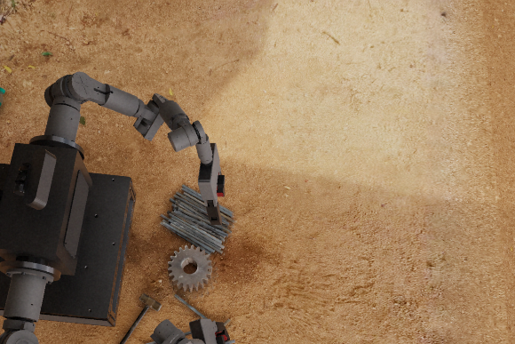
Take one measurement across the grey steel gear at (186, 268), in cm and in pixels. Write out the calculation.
Physical size ≈ 18.1 cm
Opposite edges: (166, 268), (212, 268)
Size in pixels = 212 − 166 = 46 px
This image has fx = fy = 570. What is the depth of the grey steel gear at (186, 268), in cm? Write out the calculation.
Distance = focal length × physical size ÷ size in pixels = 570 × 18.1 ÷ 46 = 224.3 cm
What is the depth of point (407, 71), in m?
2.722
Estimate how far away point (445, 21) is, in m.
2.832
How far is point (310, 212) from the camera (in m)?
2.447
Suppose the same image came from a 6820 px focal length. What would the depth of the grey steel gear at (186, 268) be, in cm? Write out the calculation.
Distance = focal length × physical size ÷ size in pixels = 6820 × 18.1 ÷ 46 = 2683.5 cm
